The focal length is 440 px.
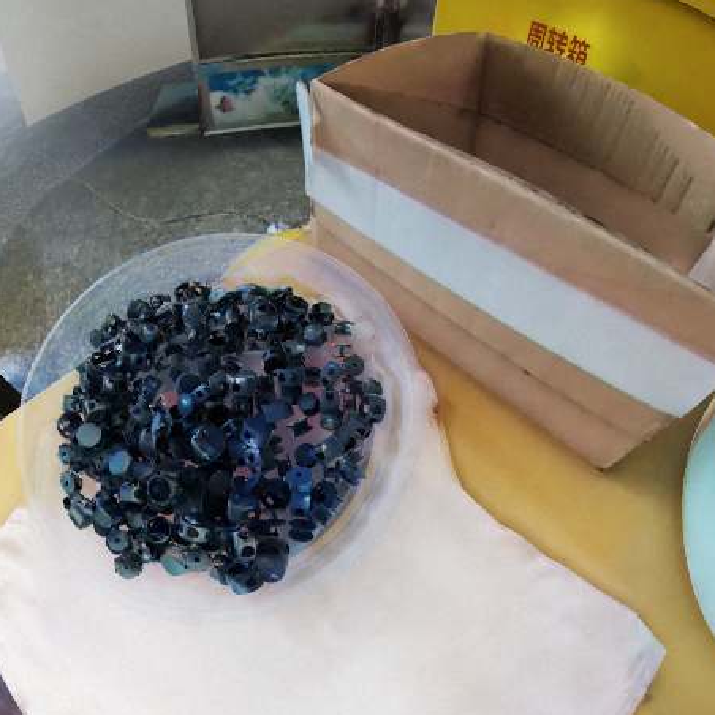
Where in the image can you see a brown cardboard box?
[511,168]

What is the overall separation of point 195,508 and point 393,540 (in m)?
0.107

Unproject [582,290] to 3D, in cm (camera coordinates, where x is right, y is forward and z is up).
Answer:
(9.4, 16.4, 2.7)

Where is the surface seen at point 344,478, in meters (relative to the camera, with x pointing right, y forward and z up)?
(-0.007, 0.221, -0.063)

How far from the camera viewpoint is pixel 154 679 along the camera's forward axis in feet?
0.564

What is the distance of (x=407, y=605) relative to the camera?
0.203 metres

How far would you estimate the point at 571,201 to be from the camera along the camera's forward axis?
1.197 ft

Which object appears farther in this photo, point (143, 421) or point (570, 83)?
point (570, 83)

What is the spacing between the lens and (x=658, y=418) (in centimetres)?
18.1

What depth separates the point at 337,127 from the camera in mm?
213

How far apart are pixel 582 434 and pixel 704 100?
0.410 metres

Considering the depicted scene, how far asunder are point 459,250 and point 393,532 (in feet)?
0.497

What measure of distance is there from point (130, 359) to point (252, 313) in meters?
0.081

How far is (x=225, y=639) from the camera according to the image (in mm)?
190

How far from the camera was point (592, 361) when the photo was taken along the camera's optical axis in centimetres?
18.5

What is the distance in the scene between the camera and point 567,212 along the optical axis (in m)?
0.145

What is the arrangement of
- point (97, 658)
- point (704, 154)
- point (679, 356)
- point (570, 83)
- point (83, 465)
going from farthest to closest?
1. point (570, 83)
2. point (704, 154)
3. point (83, 465)
4. point (97, 658)
5. point (679, 356)

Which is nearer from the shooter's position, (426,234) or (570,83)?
(426,234)
